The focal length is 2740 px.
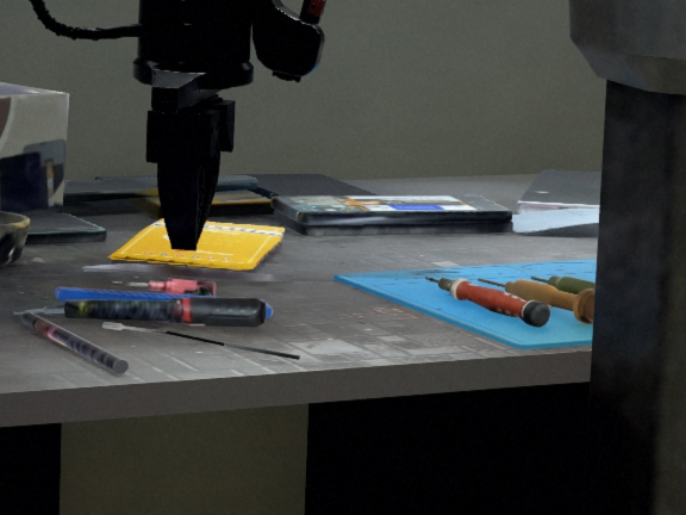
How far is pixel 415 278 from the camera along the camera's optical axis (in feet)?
5.782

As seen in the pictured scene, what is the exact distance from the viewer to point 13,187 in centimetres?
190.9

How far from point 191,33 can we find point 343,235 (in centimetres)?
33.5

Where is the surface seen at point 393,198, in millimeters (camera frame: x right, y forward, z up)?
(37, 1999, 43)

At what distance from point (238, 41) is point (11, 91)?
1.050 feet

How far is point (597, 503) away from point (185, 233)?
0.317 meters

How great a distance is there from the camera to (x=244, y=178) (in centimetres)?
205.0

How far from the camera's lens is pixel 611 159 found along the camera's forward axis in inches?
58.76

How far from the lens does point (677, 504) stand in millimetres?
1455

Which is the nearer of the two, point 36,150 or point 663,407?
point 663,407

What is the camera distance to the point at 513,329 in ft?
5.288

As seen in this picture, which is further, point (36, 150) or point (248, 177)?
point (248, 177)

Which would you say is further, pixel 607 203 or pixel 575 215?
pixel 575 215

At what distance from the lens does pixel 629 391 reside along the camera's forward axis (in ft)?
4.842

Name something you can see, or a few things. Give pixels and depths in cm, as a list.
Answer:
- black marker pen [151, 309]: 159.2 cm
- thin pen [64, 335]: 152.1 cm
- yellow pack [210, 247]: 181.4 cm
- opened phone [315, 208]: 194.0 cm

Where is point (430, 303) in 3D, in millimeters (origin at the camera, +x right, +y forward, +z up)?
(54, 1681, -28)

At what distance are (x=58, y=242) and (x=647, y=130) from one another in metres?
0.534

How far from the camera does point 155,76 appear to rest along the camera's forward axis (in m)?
1.615
